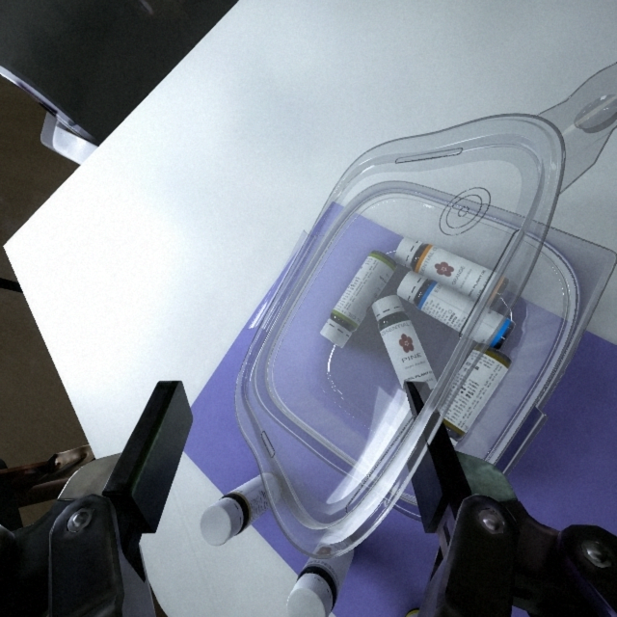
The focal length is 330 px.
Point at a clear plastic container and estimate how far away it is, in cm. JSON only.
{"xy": [332, 443], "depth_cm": 12.3}
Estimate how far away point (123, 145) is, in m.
0.411
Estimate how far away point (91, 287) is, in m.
0.374
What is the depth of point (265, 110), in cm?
35.4
